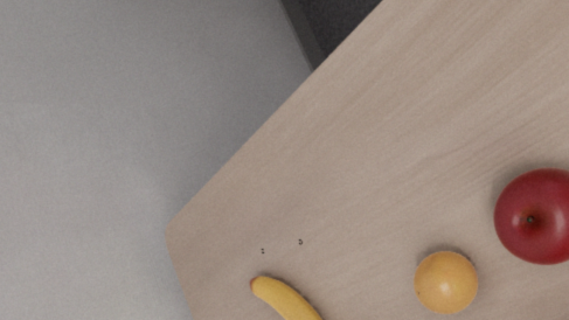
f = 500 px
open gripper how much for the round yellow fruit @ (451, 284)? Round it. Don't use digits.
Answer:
six centimetres
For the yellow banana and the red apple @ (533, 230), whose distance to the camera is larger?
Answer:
the yellow banana
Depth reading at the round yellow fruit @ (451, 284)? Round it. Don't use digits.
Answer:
forty-four centimetres
